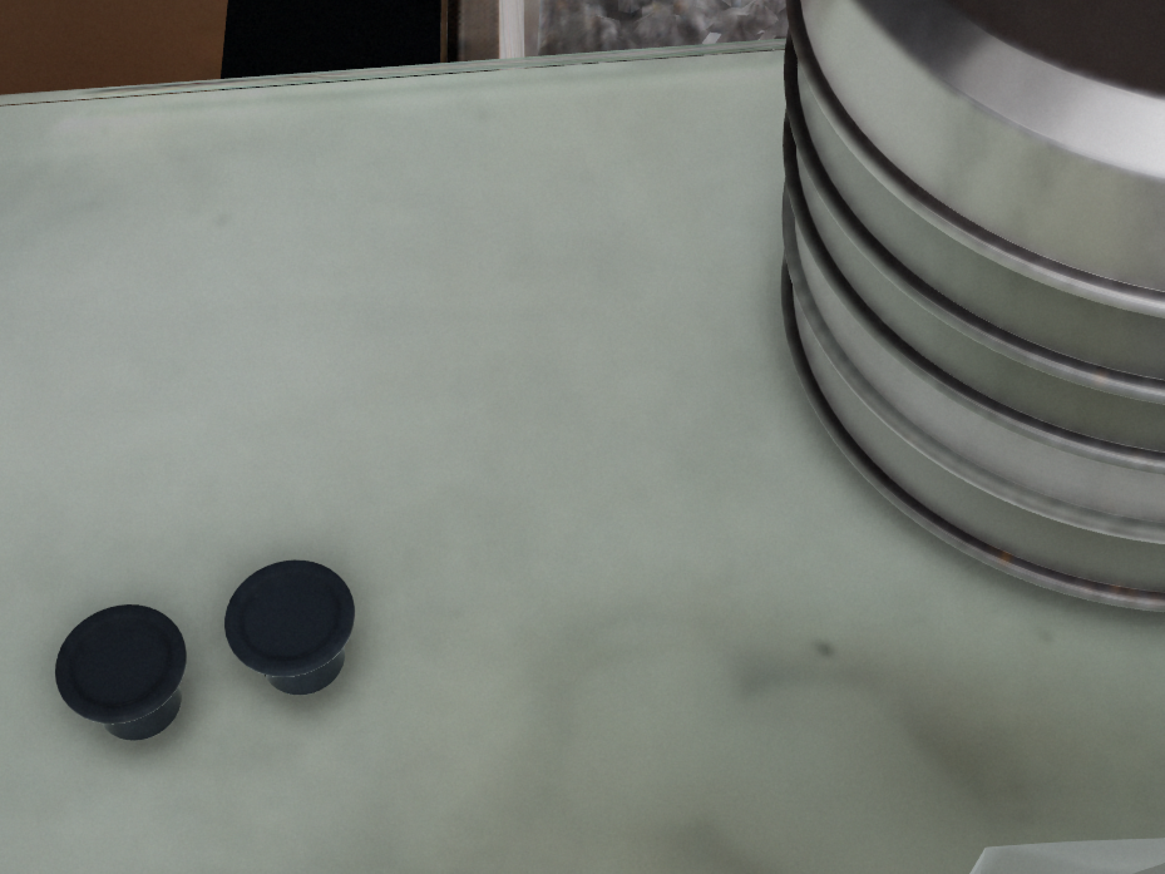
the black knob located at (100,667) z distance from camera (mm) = 403
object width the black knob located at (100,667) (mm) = 25
